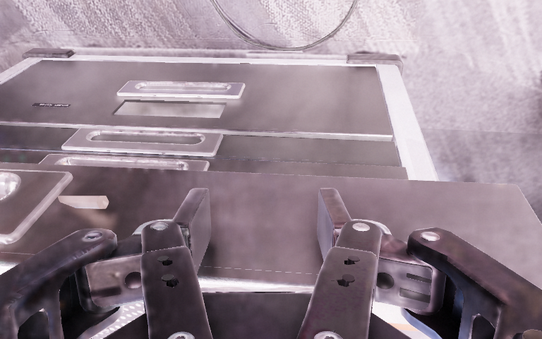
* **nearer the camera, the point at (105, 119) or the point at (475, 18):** point at (105, 119)
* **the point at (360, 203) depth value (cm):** 19
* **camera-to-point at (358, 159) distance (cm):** 49
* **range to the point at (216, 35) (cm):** 93
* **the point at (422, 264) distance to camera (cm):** 11
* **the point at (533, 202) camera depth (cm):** 108
